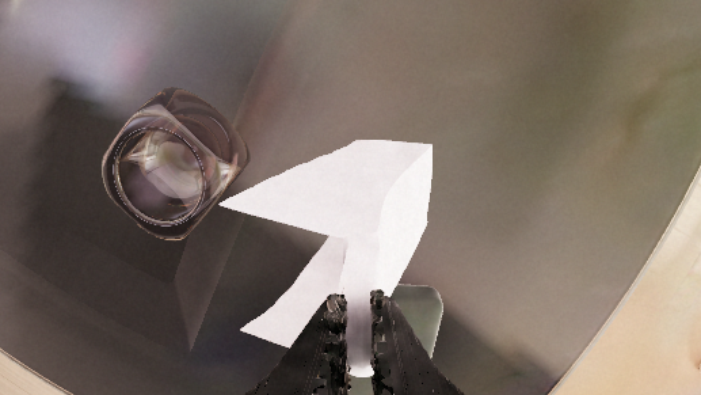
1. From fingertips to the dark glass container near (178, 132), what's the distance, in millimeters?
136 mm
